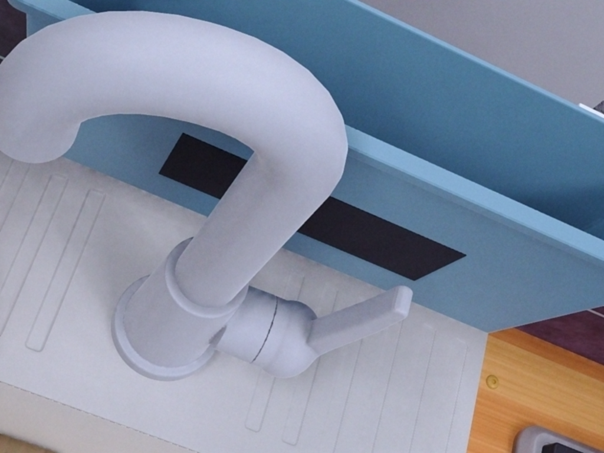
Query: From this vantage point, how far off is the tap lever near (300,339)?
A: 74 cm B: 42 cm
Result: B
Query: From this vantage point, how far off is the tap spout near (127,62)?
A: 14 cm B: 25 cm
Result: B
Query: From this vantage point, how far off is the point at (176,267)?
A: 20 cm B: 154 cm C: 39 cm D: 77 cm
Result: C
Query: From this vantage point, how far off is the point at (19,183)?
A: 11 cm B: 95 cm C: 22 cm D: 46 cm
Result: D
